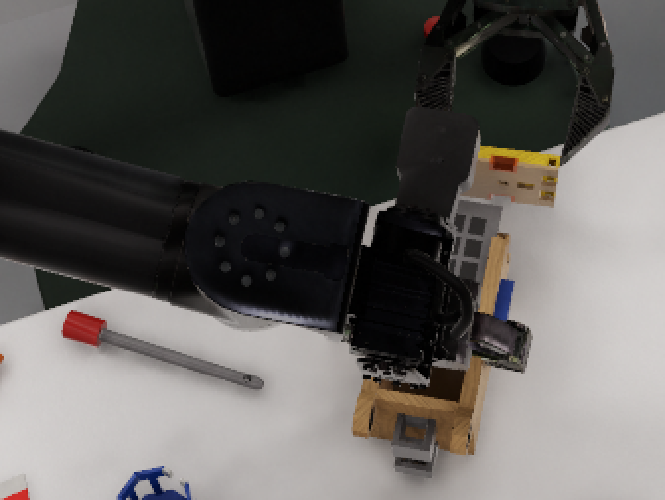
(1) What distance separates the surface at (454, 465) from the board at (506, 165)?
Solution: Approximately 22 centimetres.
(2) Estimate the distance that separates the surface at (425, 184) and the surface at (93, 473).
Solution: Approximately 38 centimetres.
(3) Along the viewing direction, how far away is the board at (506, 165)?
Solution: Approximately 153 centimetres.
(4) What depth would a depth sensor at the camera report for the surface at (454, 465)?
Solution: Approximately 154 centimetres.
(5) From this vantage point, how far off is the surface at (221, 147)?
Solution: Approximately 220 centimetres.
